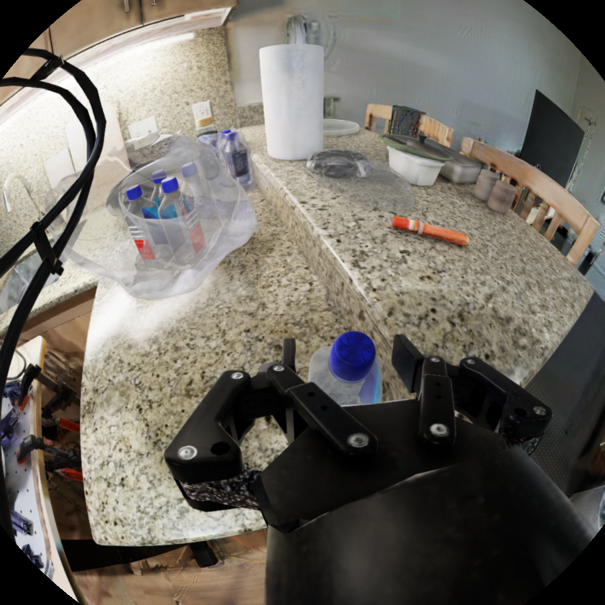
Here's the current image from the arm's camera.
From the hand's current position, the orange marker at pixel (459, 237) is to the right.
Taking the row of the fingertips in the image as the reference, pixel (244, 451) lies below it.
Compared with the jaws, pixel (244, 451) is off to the left.
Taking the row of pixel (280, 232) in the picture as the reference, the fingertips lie below it.
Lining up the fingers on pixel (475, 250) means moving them 24.2 cm to the right and 6.3 cm up.
